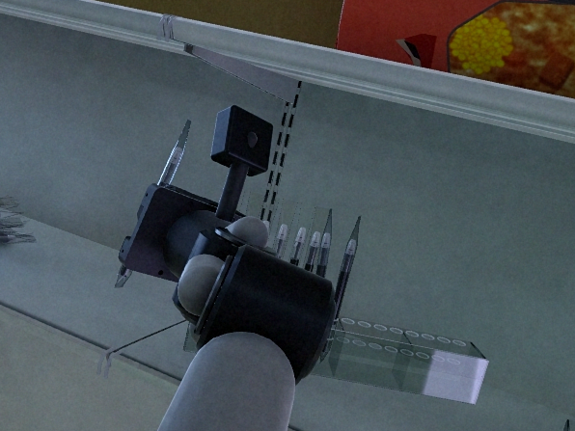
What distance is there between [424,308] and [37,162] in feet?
1.975

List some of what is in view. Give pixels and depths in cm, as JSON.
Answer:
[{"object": "clear display holder", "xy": [444, 368], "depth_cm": 63.6}, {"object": "black pen", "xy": [168, 175], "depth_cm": 55.3}]

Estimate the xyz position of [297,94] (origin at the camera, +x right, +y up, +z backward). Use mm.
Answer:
(13, 149, -780)

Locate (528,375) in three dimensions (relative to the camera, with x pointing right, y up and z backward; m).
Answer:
(0.270, -0.180, -0.701)

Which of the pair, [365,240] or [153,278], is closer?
[365,240]

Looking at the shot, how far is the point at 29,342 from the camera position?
988 millimetres

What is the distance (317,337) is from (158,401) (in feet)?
2.150

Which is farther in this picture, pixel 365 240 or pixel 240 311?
pixel 365 240

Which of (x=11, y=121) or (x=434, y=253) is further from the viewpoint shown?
(x=11, y=121)

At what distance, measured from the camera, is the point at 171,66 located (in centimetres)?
84.6

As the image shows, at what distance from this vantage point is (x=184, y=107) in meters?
0.843

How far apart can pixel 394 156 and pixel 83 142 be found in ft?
1.483

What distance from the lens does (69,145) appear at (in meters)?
0.923

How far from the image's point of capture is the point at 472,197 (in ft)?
2.325

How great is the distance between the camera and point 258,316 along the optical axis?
31.0cm

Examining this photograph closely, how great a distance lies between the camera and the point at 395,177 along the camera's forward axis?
741mm

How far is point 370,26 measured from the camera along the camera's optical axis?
491 millimetres

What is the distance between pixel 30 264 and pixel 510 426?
0.563m
